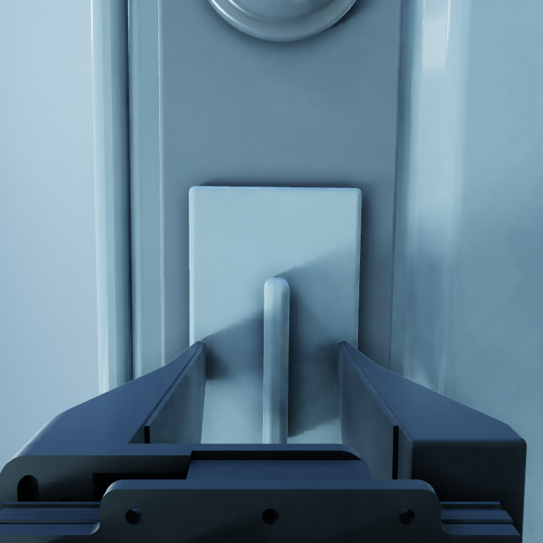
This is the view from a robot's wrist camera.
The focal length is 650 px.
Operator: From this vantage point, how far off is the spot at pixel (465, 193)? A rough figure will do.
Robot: Estimated at 18 centimeters.
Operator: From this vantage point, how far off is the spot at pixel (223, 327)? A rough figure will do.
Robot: Estimated at 19 centimeters.
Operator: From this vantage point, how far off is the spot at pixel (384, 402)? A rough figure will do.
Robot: Estimated at 13 centimeters.
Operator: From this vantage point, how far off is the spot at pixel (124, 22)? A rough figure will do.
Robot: Estimated at 19 centimeters.
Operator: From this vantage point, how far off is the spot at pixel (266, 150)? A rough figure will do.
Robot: Estimated at 19 centimeters.
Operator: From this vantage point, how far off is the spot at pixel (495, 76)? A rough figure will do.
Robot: Estimated at 17 centimeters.
